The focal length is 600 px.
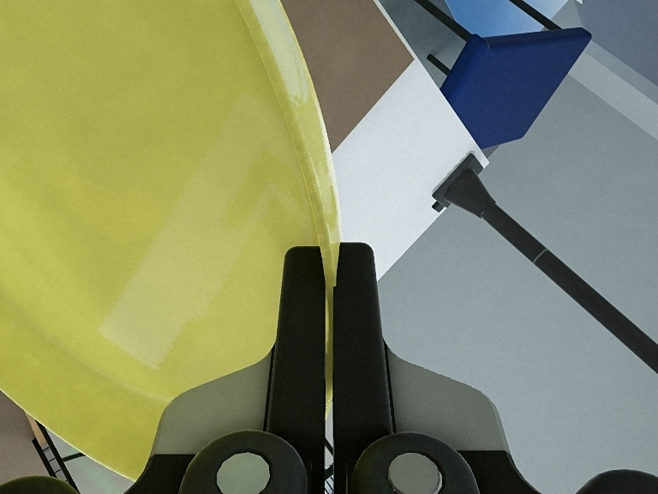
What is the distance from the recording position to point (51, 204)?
152mm

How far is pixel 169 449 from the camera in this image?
6.6cm

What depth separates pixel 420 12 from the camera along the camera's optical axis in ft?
6.003

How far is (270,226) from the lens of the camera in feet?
0.365

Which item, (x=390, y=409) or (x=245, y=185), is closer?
(x=390, y=409)

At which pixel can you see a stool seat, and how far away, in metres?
(502, 107), 1.645 metres

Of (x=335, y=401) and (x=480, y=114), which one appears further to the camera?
(x=480, y=114)

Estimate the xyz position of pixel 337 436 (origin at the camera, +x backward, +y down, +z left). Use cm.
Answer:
(-6.4, 2.0, -0.1)

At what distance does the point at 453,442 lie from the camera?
65 millimetres

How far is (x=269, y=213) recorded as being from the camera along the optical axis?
0.110m

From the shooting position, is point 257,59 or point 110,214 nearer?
point 257,59

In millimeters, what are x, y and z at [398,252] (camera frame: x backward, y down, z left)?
(-879, 8, -102)

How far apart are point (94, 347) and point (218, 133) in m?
0.104

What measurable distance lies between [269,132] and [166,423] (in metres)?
0.051

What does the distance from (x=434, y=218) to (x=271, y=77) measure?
81.9cm

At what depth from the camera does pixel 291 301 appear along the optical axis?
0.082 metres

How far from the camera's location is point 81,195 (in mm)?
143

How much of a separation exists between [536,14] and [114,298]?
1.838 meters
